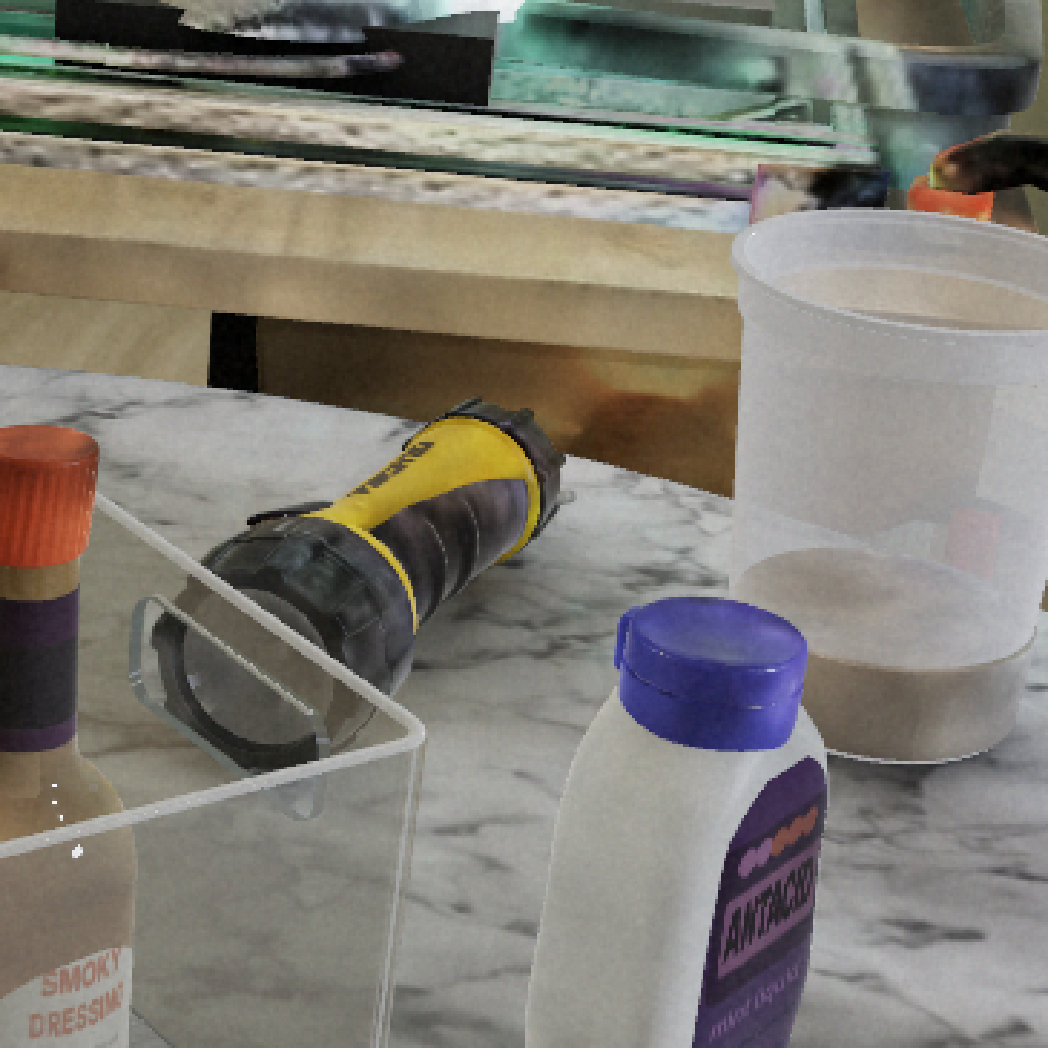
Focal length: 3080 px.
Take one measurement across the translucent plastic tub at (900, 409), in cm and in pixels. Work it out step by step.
Real size ≈ 17.1 cm
Opposite edges: (931, 213), (931, 763)
Apparent size = 763 - 213 = 550 px
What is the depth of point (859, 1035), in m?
0.767
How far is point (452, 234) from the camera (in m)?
1.154
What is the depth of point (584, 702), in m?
0.928
